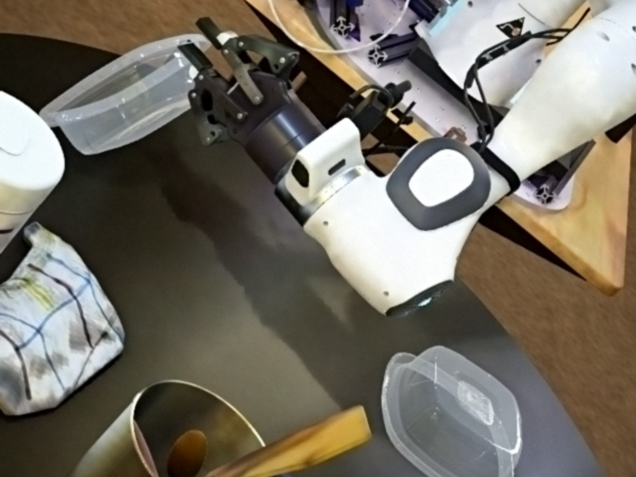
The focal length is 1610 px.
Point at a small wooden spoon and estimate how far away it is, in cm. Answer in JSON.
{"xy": [185, 451], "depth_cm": 115.3}
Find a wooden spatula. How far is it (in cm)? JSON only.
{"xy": [305, 442], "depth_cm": 118.9}
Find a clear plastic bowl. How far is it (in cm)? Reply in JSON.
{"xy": [119, 102], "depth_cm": 158.0}
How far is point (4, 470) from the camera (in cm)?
127.8
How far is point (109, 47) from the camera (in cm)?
352.0
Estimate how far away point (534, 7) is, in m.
2.132
